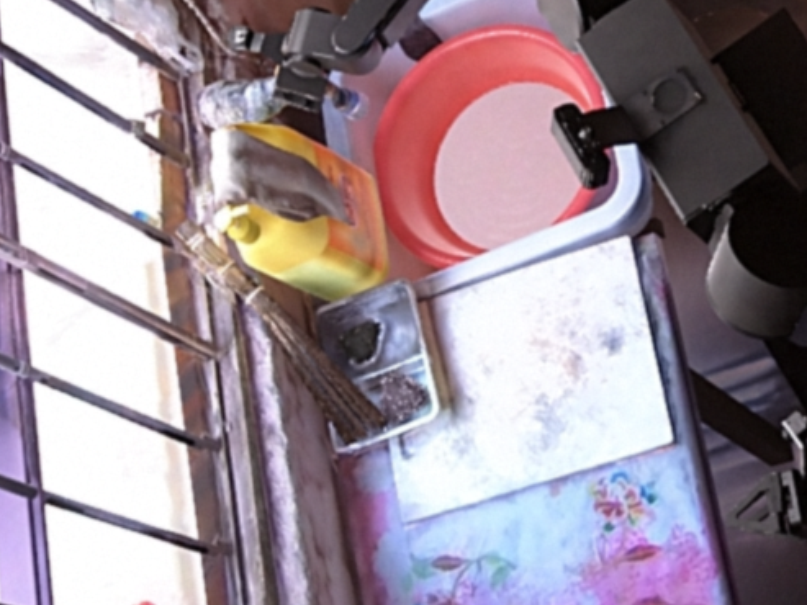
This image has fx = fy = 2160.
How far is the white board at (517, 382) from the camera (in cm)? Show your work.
True span ~ 29.5 cm
Edge pixels: (486, 279), (547, 482)
Span in the image = sqrt((547 - 486)**2 + (482 - 279)**2) = 212 px
Distance = focal length * true span / span in the image = 2160 * 29.5 / 212 = 300.6 cm
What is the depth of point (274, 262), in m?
2.863
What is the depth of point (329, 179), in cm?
295.0
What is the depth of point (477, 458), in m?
2.846
